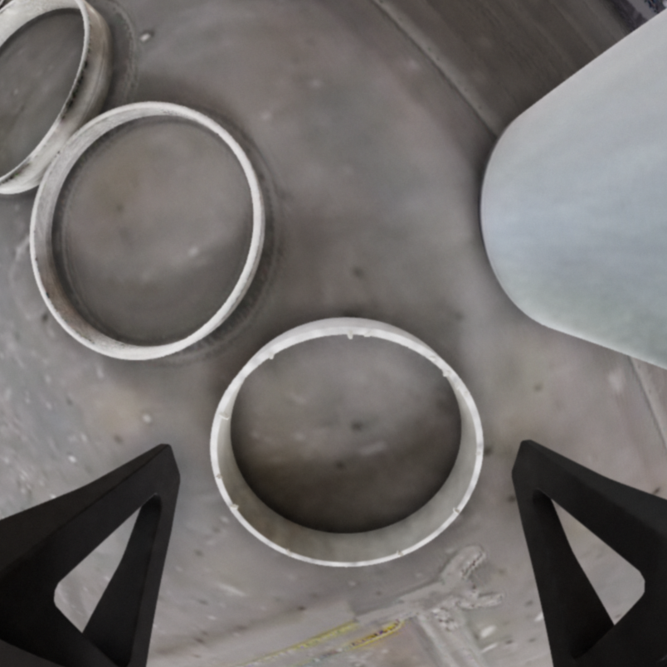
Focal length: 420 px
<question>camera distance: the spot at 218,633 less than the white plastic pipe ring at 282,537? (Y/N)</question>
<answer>N</answer>
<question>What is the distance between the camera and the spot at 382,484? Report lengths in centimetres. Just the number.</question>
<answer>12.5</answer>
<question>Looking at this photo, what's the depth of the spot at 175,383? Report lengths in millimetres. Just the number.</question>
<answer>120</answer>
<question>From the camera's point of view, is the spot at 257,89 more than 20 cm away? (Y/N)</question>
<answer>N</answer>
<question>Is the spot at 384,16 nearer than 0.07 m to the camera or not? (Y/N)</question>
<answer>N</answer>
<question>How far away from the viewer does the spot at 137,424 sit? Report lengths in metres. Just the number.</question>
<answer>0.123</answer>
